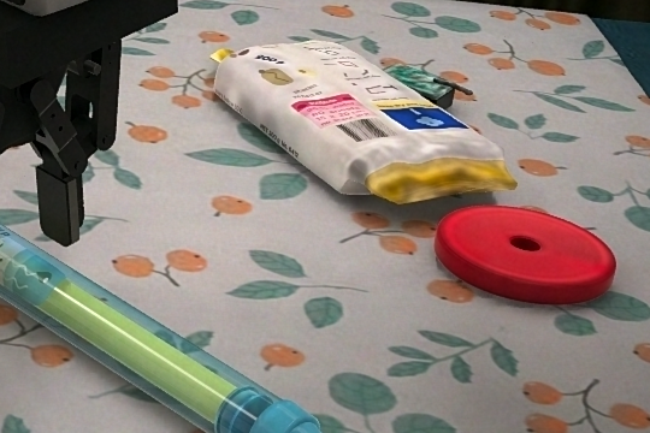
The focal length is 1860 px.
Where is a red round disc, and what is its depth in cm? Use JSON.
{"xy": [557, 272], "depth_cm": 97.4}
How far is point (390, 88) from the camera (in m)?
1.14
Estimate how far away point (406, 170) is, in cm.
103.8
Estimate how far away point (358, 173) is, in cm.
103.4
